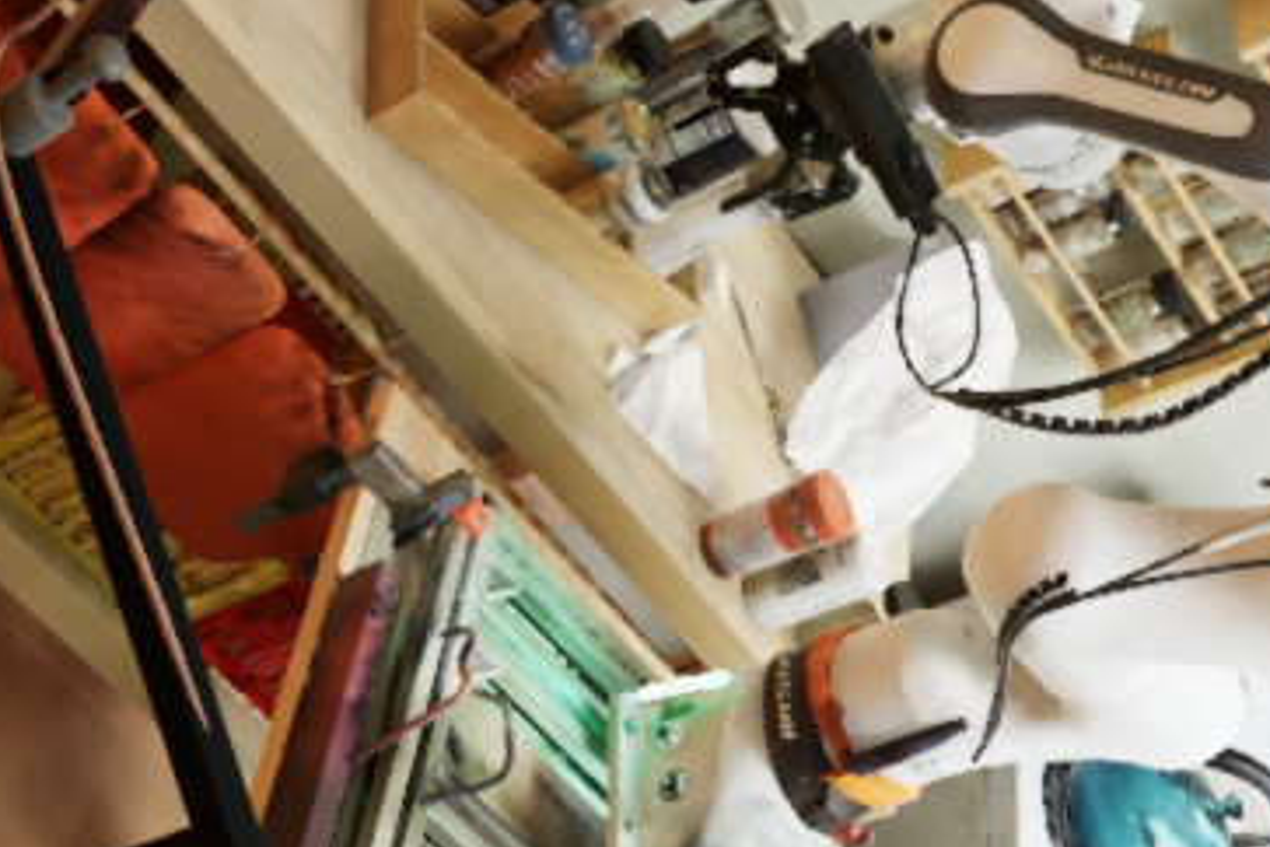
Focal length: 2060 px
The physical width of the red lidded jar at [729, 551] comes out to 0.05 metres.
